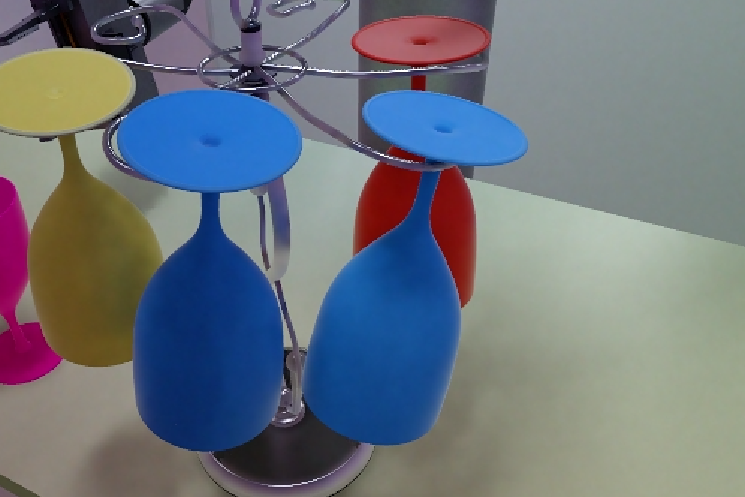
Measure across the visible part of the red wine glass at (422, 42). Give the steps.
Actual size ≈ 7.3 cm
Endpoints: (351, 42), (490, 42)
Size in the image = 490 - 351 = 139 px
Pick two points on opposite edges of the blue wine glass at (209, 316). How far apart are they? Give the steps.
Actual size ≈ 18.1 cm
Endpoints: (209, 89), (209, 451)
Size in the image = 451 - 89 = 362 px
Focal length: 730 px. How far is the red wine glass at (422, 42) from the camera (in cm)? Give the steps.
Depth = focal length * actual size / size in the image = 730 * 7.3 / 139 = 38.3 cm
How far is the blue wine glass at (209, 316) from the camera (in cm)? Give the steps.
Depth = focal length * actual size / size in the image = 730 * 18.1 / 362 = 36.5 cm
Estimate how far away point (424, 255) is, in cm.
35.4
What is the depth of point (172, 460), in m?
0.571
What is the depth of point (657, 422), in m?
0.577
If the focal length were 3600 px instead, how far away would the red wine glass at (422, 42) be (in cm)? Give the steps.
Depth = focal length * actual size / size in the image = 3600 * 7.3 / 139 = 189.1 cm
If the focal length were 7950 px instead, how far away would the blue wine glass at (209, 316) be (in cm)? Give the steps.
Depth = focal length * actual size / size in the image = 7950 * 18.1 / 362 = 397.5 cm
